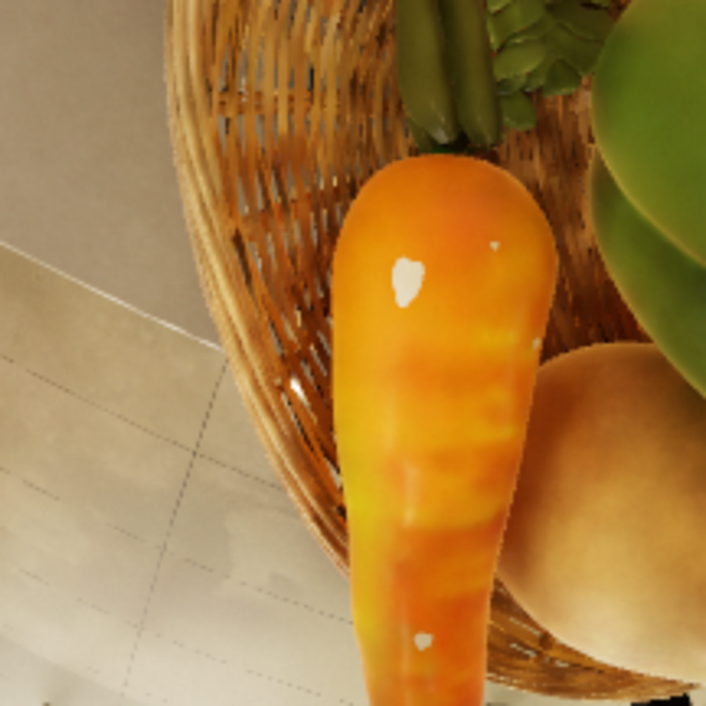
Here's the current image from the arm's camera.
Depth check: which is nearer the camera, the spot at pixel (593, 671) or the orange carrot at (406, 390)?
The orange carrot at (406, 390).
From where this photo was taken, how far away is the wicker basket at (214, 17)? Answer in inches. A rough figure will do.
4in.
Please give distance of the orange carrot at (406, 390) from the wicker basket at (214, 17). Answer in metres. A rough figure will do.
0.06m.
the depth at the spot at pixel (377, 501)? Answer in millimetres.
105mm.
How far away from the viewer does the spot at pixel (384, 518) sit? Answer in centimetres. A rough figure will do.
10cm.
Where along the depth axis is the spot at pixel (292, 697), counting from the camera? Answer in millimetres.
1573mm.
